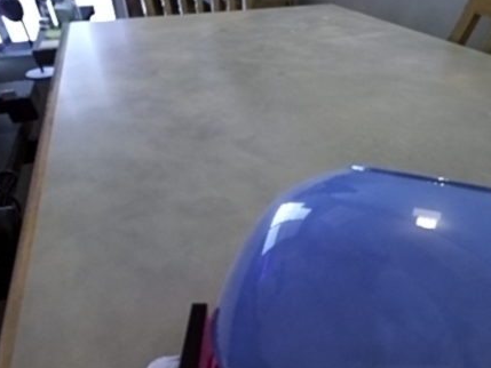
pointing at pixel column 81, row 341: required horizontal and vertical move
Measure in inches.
left: 3.3 inches, down: 1.5 inches
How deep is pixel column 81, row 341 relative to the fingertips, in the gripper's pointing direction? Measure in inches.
approximately 0.9 inches
